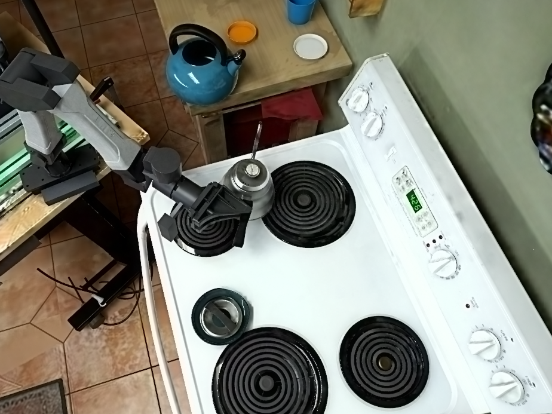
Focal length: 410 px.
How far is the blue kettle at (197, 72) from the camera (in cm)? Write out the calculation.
Physical size ≈ 19.5 cm
Edge pixels: (187, 102), (212, 31)
Size in the image = √((212 − 187)² + (102 − 31)²) = 75 px
Depth = focal length × physical size / size in the image = 410 × 19.5 / 75 = 106.6 cm
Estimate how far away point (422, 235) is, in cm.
81.9
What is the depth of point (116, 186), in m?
2.07
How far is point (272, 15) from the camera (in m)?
1.29
